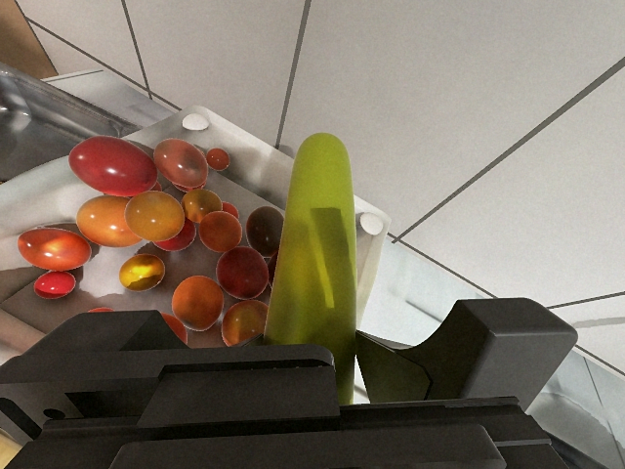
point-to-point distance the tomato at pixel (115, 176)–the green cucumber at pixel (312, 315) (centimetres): 28.5
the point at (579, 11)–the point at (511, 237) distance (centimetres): 31.0
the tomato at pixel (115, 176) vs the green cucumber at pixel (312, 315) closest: green cucumber
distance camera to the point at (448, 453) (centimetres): 2.6
